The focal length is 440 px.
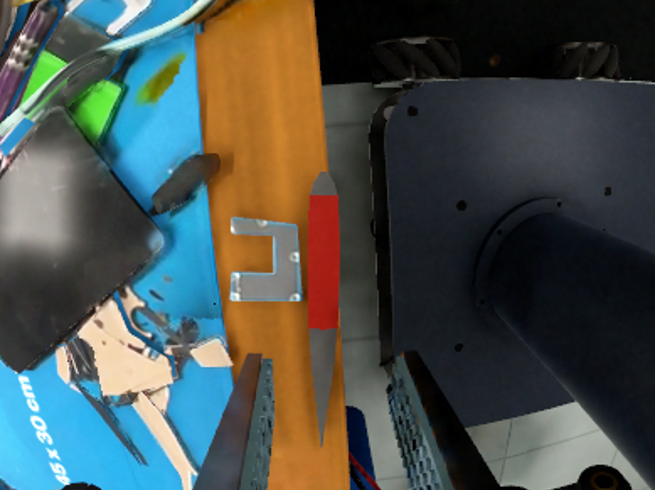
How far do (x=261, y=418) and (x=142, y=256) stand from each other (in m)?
0.079

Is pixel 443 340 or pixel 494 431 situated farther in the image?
pixel 494 431

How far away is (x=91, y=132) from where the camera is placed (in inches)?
5.38

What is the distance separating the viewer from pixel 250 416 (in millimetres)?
98

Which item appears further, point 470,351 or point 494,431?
point 494,431

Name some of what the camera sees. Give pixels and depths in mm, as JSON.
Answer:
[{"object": "red tweezers", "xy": [329, 266], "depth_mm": 152}, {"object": "black phone screen panel", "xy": [7, 258], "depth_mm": 146}, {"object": "small metal bracket", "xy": [246, 285], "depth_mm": 157}]

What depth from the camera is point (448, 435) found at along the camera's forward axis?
0.299ft

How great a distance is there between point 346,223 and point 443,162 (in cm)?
30.6

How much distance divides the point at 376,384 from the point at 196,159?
0.795 metres

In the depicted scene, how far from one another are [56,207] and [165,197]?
45mm

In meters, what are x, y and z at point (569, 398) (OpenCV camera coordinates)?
(0.379, 0.246, 0.585)

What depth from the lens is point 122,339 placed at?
15.6cm

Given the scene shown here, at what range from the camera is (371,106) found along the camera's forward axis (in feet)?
2.320

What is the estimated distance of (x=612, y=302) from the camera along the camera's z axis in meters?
0.291

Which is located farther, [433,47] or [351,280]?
[351,280]

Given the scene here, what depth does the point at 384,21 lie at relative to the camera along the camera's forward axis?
0.661 metres

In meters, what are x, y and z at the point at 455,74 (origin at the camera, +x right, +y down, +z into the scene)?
(0.189, -0.243, 0.579)

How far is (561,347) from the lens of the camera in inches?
13.23
